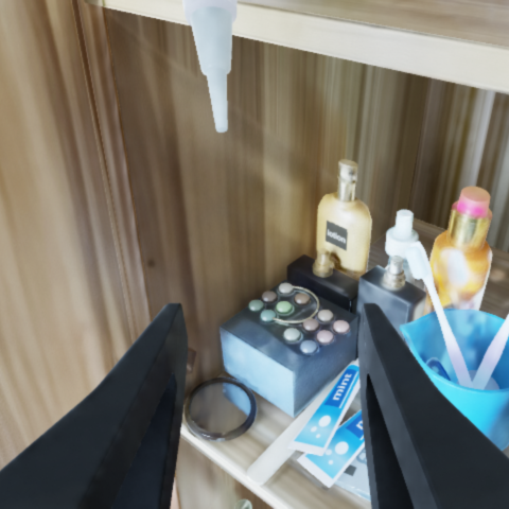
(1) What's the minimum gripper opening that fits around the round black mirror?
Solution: 69 millimetres
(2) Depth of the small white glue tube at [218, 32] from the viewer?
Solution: 146 millimetres
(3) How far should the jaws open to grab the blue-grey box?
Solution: 120 millimetres
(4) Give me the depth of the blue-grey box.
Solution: 559 millimetres
